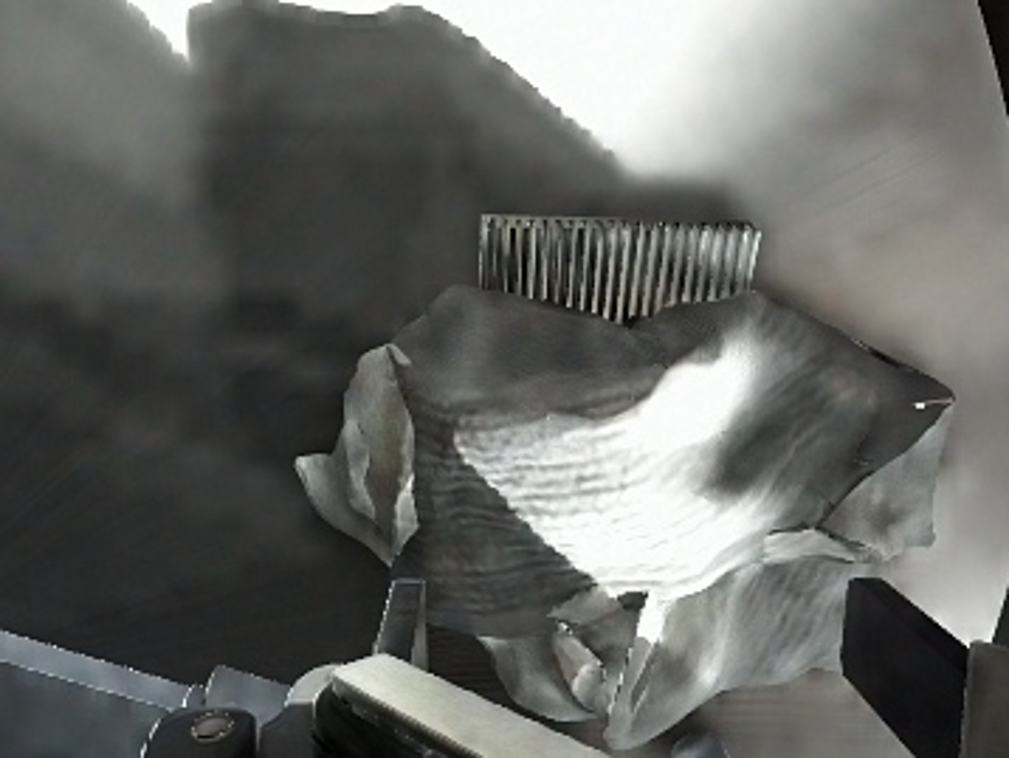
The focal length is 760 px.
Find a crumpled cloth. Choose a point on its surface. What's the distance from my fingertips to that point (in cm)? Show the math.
Where the fingertips would meet: at (623, 594), depth ≈ 16.8 cm
Crumpled cloth: at (613, 539), depth ≈ 19.5 cm
Ahead = object depth - fingertip depth = 19.5 - 16.8 = 2.7 cm
Right of the fingertips ≈ 0.2 cm
Down from the fingertips ≈ -0.6 cm
Straight-line distance = √(ahead² + right² + down²) = √(2.7² + 0.2² + (-0.6)²) = 2.8 cm
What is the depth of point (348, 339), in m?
0.242
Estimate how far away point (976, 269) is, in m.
0.235
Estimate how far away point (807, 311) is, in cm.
24.1
